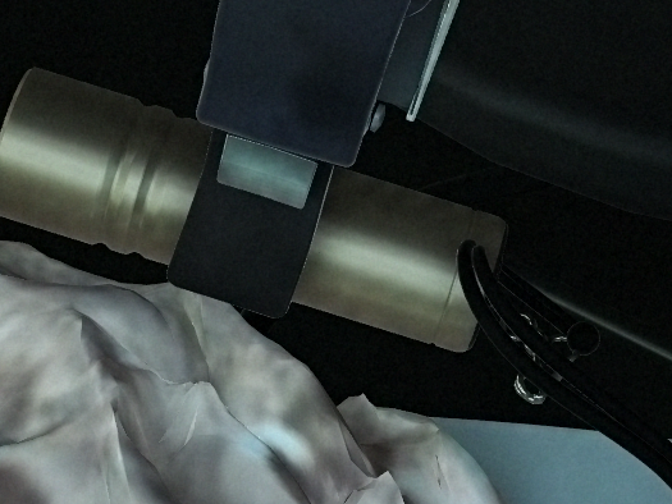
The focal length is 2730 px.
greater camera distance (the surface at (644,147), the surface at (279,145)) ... surface at (644,147)
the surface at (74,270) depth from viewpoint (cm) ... 59.7
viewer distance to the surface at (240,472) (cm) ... 56.9
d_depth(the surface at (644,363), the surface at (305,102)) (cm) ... 176.6
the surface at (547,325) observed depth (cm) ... 222.6
